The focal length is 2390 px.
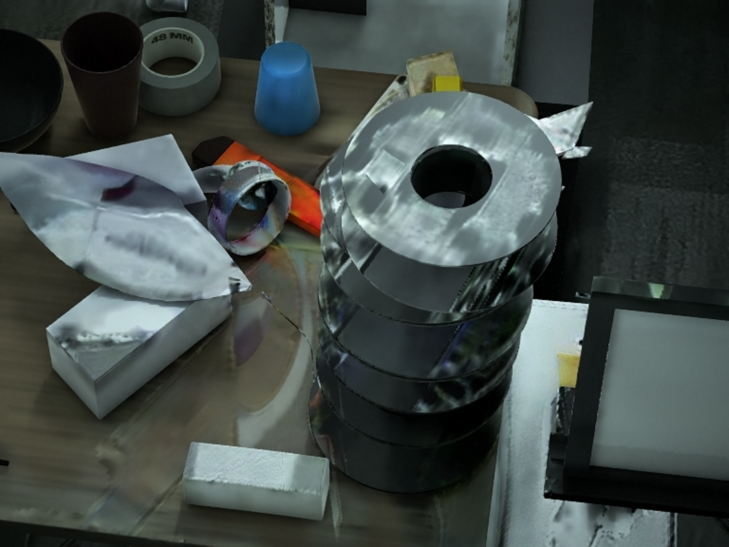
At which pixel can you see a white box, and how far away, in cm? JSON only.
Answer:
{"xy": [93, 359], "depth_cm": 244.3}

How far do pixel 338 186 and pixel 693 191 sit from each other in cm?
142.6

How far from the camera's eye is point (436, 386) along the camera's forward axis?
2.348 meters

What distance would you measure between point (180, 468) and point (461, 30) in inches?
34.43

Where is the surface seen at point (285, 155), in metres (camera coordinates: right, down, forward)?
(-0.089, -0.133, 2.694)

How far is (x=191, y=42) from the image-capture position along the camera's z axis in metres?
2.746

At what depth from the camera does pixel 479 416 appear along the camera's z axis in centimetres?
240.4

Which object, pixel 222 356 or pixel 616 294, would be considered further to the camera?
pixel 222 356

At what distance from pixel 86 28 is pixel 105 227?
25.8 cm

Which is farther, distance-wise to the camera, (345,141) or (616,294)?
(345,141)

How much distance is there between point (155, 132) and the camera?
2.711m

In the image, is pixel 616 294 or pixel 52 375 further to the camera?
pixel 52 375

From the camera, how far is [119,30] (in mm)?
2651

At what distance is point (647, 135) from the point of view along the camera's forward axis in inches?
142.86

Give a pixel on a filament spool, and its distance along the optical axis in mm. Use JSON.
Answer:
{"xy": [373, 465], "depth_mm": 2454}

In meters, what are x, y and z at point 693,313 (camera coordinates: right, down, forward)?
(0.270, 0.033, 1.963)

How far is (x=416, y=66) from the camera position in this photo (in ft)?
8.862

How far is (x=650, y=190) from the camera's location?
3567 millimetres

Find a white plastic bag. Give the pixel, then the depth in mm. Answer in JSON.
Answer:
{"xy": [85, 204], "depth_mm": 2542}

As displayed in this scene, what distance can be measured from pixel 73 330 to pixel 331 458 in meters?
0.296
